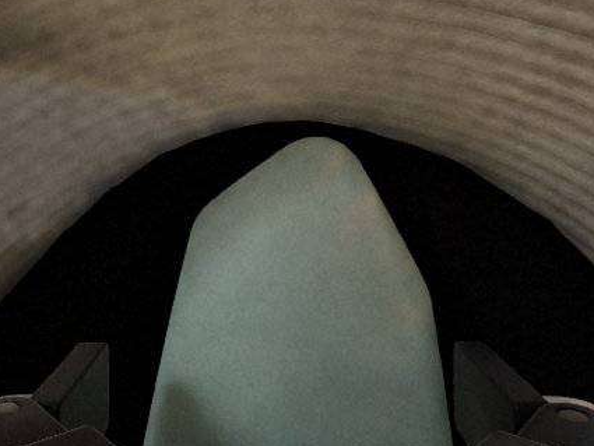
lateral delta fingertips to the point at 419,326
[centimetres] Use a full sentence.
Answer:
The side-to-side move that centers the gripper on the point at 419,326 is 4.0 cm right.
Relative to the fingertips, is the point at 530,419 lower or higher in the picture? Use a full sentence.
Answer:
In the picture, the point at 530,419 appears lower than the fingertips.
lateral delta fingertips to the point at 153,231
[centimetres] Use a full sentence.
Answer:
The side-to-side move that centers the gripper on the point at 153,231 is 4.4 cm left.
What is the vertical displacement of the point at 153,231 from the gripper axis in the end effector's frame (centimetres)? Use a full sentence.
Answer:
Measured in the wrist cam image, the point at 153,231's vertical distance from the end effector's aim line is 2.9 cm up.
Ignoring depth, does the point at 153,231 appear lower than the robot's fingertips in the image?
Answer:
No.
